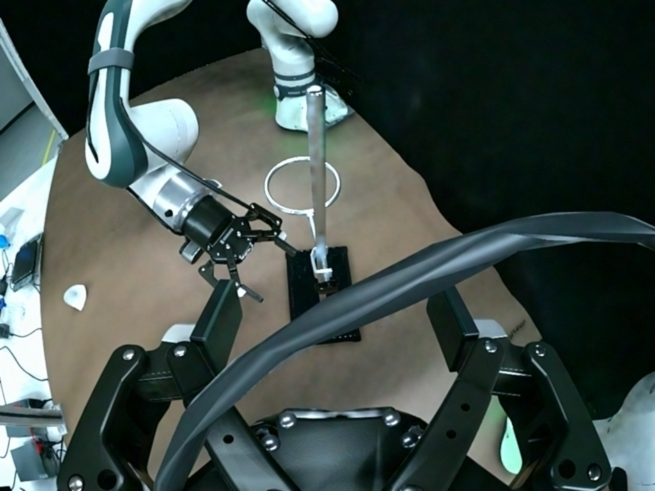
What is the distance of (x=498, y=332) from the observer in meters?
0.09

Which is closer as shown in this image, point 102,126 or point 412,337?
point 102,126

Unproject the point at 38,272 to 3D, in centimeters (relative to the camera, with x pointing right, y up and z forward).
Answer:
(-95.7, -9.0, 58.4)

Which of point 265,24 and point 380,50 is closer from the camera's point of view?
point 265,24

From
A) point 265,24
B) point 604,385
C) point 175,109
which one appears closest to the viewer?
point 175,109

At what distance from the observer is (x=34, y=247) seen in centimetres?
58.7

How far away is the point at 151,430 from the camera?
2.70 inches

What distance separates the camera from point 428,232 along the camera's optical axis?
64.2 centimetres

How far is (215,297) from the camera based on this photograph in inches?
4.13

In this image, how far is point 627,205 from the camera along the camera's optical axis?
24.7 centimetres

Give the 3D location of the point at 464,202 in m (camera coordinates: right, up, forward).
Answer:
(0.306, 0.095, 0.580)

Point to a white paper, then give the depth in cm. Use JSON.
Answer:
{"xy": [78, 292], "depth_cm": 55.6}

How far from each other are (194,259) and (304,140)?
49.2 cm

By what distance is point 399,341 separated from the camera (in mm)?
531

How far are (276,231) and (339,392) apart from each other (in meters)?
0.32

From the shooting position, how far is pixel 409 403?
0.47 m

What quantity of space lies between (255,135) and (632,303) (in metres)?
1.01

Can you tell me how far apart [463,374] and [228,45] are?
58.69 inches

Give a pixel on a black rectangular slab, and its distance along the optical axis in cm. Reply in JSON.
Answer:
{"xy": [333, 270], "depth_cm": 57.8}
